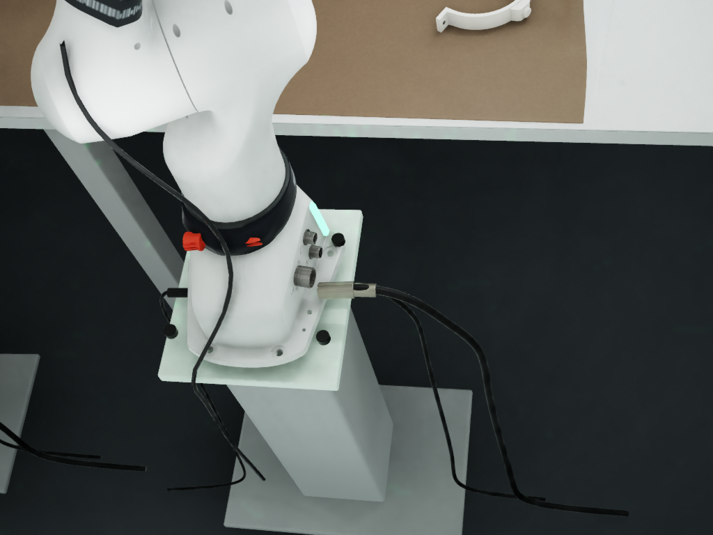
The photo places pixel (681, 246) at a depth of 71.3 in.
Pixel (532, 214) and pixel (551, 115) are 31.5 in apart.
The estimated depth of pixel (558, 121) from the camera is 43.4 in.
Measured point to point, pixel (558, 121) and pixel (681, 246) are 31.8 in apart.
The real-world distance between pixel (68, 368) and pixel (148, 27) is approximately 46.8 in.
